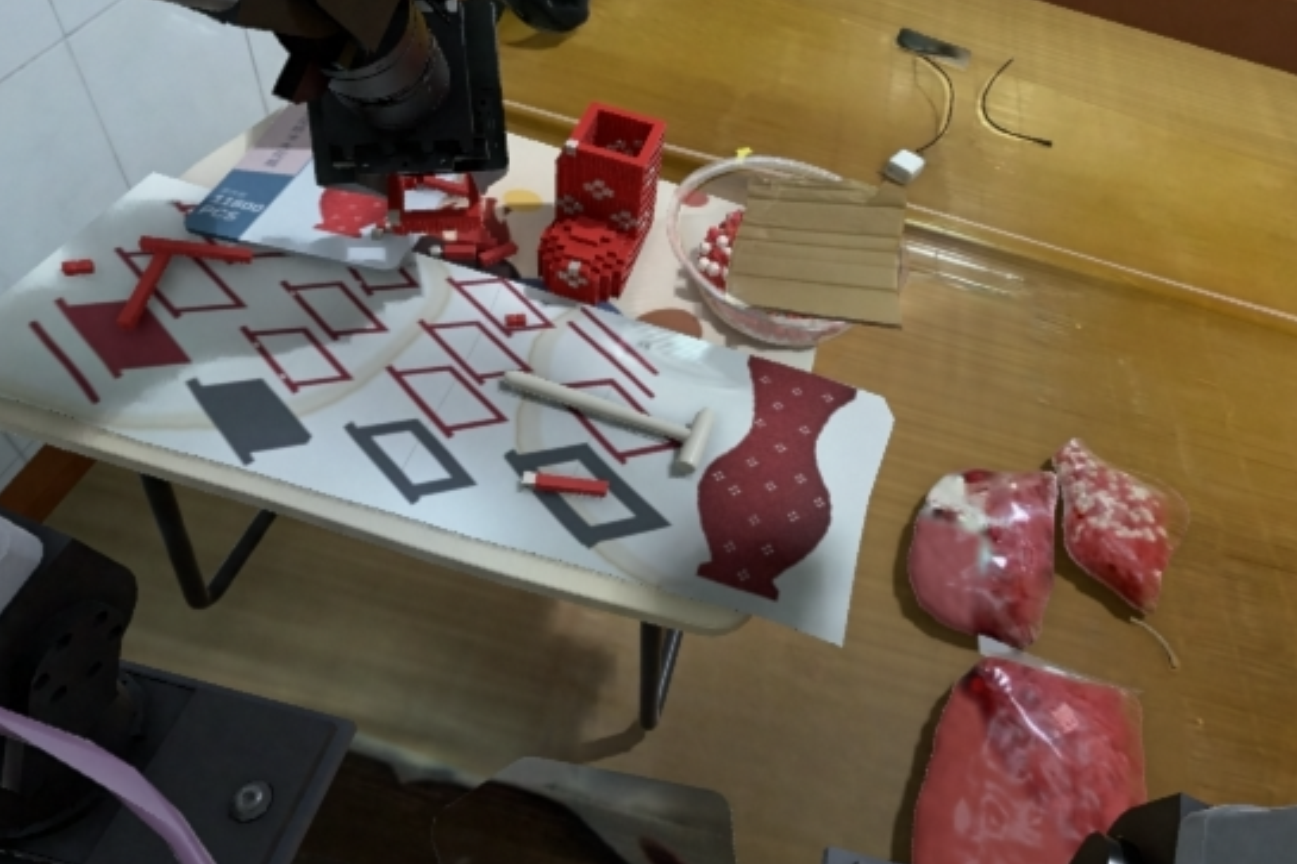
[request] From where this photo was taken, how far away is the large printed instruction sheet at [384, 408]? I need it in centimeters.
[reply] 51.9
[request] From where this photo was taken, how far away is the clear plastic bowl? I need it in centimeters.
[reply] 58.7
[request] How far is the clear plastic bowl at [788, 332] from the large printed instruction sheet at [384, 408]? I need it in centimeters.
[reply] 26.3
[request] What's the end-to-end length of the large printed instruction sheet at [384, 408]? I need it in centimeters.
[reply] 55.0
